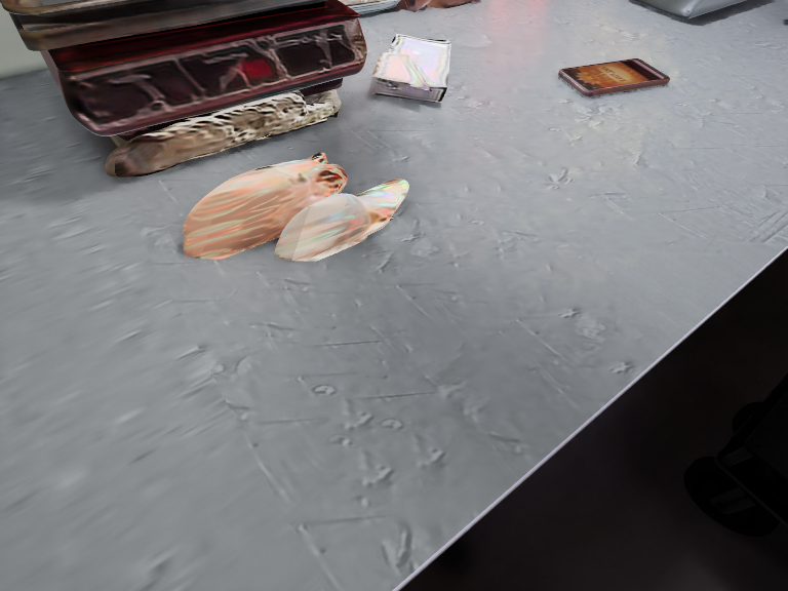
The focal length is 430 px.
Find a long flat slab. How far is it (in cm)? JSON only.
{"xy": [161, 151], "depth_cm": 47.2}
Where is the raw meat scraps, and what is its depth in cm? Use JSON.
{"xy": [315, 240], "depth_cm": 41.2}
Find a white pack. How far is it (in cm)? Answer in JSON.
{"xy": [430, 49], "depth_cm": 66.4}
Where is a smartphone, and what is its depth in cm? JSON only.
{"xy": [625, 80], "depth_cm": 68.2}
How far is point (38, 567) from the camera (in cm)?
25.2
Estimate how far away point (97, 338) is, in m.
0.349
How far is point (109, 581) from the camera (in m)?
0.250
